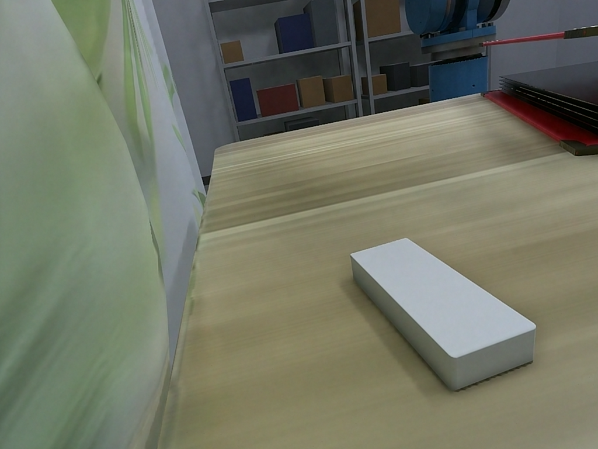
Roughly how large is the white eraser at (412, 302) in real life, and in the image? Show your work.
True size: about 5.3 cm
Edge pixels: (351, 261), (511, 368)
Size in the image = sqrt((511 - 351)^2 + (368 - 261)^2) = 192 px
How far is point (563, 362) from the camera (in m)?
0.08
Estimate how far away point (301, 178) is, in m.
0.26
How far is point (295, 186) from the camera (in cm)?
24.3
